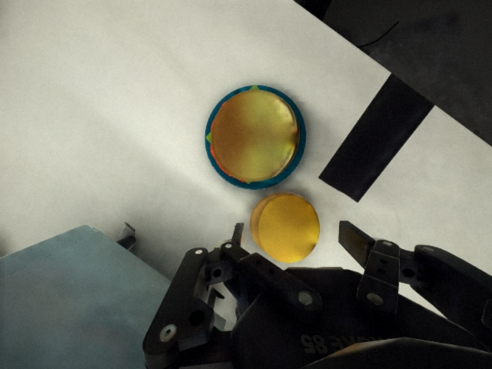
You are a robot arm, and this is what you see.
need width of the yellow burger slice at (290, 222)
5.9 cm.
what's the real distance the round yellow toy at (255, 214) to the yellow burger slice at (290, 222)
3.5 cm.
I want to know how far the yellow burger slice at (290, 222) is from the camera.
15.7 cm.
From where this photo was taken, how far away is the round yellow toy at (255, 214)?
16.3 cm.
